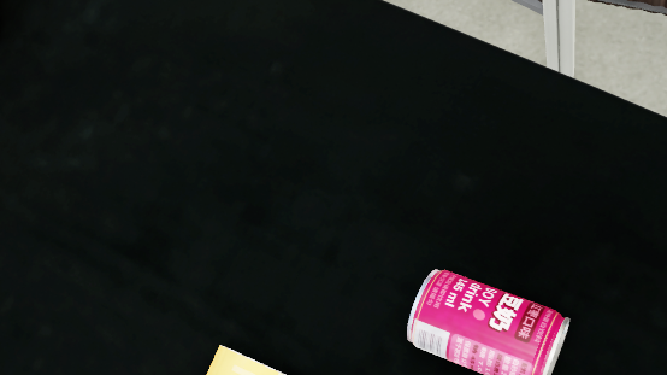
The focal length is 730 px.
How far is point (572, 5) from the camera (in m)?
1.05
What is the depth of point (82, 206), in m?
0.57
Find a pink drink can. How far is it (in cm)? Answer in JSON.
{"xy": [474, 335], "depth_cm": 42.7}
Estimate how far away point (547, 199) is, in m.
0.49
